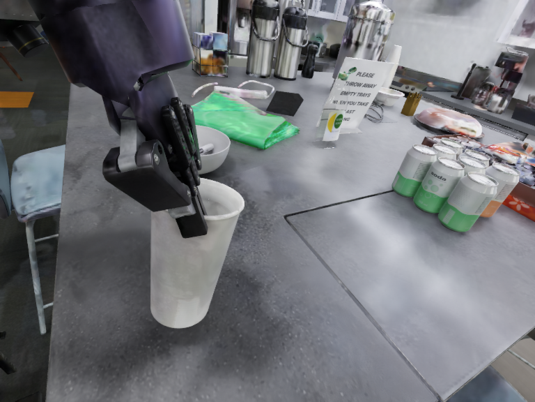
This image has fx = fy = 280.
Prompt: How far is the green white can at (464,206) from me, looking through this camera?
Response: Approximately 0.561 m

Prompt: Tell me the actual length of the green white can at (464,206).
Response: Approximately 0.131 m

Prompt: Measure the green folded cloth at (222,104) to the green white can at (464,206), straight line.
Response: Approximately 0.767 m

Prompt: Which of the airpot at (290,27) and the green folded cloth is at the greater distance from the camera?
Response: The airpot

